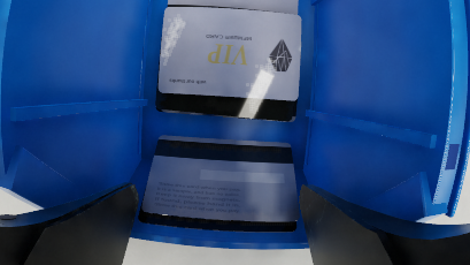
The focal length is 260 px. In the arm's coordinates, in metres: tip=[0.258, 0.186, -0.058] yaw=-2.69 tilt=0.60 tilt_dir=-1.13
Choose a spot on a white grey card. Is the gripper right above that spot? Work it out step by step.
White grey card: pixel (236, 171)
Spot straight below the gripper: (217, 166)
Offset right in the picture ~ 0.011 m
Offset up in the picture ~ -0.002 m
Picture right, in the arm's axes = (cos(yaw), sin(yaw)) = (cos(-2.69), sin(-2.69)) = (-0.900, -0.436)
Picture up, in the arm's axes = (-sin(yaw), cos(yaw)) = (0.436, -0.900)
Move = offset right * picture right + offset up * picture up = 0.011 * (-0.900, -0.436) + (-0.002) * (0.436, -0.900) = (-0.011, -0.003) m
Goal = tip + move = (0.258, 0.186) + (-0.011, -0.003) = (0.247, 0.183) m
Distance to move = sqrt((-0.011)**2 + (-0.003)**2) = 0.011 m
Lined up (within 0.02 m)? 0.011 < 0.02, so yes
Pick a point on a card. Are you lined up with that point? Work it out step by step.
Card: pixel (193, 33)
Spot straight below the gripper: (217, 166)
Offset right in the picture ~ -0.014 m
Offset up in the picture ~ 0.078 m
Picture right, in the arm's axes = (cos(yaw), sin(yaw)) = (cos(-2.69), sin(-2.69)) = (-0.900, -0.436)
Picture up, in the arm's axes = (-sin(yaw), cos(yaw)) = (0.436, -0.900)
Move = offset right * picture right + offset up * picture up = -0.014 * (-0.900, -0.436) + 0.078 * (0.436, -0.900) = (0.047, -0.064) m
Goal = tip + move = (0.258, 0.186) + (0.047, -0.064) = (0.305, 0.122) m
Distance to move = sqrt(0.047**2 + (-0.064)**2) = 0.079 m
Lined up (within 0.02 m)? 0.079 >= 0.02, so no
